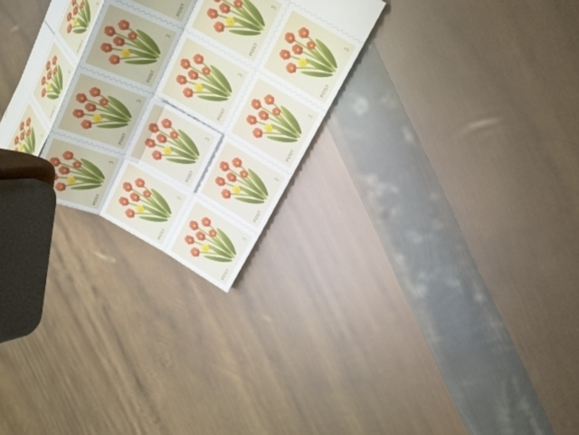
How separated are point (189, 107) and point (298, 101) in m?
0.04

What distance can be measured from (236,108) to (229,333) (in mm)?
74

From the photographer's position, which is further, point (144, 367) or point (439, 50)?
point (144, 367)

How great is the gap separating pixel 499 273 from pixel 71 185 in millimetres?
133

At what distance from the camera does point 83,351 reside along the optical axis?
273mm

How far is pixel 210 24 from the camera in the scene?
0.23 m

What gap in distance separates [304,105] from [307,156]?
0.02 meters

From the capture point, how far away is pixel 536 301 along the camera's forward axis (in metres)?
0.22

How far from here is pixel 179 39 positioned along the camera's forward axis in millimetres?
231

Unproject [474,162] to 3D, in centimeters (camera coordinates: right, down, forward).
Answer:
(5.3, -1.6, 21.9)

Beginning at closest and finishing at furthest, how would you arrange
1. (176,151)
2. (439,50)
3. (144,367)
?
1. (439,50)
2. (176,151)
3. (144,367)

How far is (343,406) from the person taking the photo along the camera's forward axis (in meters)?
0.25

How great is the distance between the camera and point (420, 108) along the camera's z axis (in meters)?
0.22

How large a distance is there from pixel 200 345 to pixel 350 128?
0.09m

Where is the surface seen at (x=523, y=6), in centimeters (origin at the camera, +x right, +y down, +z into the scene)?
(6.3, -5.7, 20.7)

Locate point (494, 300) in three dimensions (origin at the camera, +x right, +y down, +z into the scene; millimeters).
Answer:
(60, 24, 224)

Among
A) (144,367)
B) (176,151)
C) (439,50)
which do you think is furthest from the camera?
(144,367)

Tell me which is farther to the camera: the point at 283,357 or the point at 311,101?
the point at 283,357

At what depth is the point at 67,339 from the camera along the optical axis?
27.5 centimetres

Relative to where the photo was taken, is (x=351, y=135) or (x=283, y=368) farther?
(x=283, y=368)

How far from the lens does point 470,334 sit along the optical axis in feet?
0.75

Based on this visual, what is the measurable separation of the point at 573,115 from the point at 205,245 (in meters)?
0.12

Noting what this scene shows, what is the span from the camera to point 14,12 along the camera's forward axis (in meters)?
0.26
